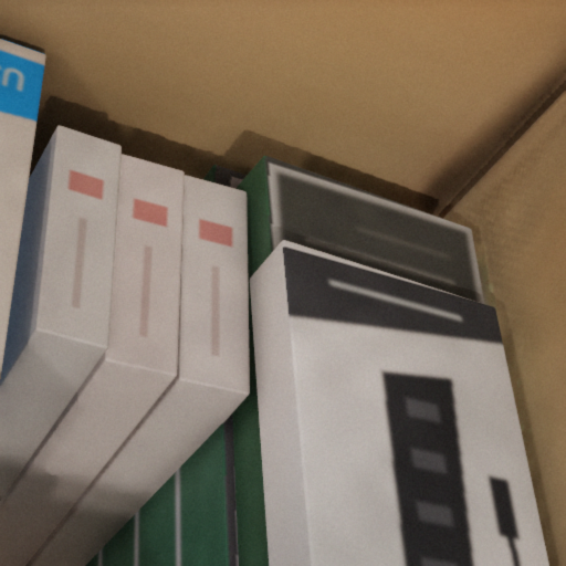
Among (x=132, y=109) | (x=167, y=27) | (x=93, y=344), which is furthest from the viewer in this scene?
(x=132, y=109)

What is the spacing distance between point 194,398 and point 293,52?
110 mm

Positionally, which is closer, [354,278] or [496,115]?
[354,278]

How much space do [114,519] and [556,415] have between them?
13.2 cm

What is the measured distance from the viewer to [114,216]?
361 mm

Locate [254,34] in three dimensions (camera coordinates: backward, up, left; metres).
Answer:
(-0.390, 0.071, 0.008)

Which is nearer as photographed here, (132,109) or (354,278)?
(354,278)

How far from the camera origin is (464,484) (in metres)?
0.342

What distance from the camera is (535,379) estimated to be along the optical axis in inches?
14.93

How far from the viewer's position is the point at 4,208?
0.346 meters

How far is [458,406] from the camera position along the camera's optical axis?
0.357 metres

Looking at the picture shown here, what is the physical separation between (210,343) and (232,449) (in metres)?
0.029

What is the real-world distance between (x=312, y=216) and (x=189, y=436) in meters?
0.072

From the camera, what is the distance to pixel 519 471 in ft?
1.162

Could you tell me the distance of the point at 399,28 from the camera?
38.9cm

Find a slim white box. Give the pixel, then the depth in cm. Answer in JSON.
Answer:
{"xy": [63, 459], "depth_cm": 37.3}

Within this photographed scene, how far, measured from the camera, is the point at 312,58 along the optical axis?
0.398 metres

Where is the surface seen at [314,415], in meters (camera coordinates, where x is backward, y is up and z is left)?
(-0.330, -0.032, -0.008)
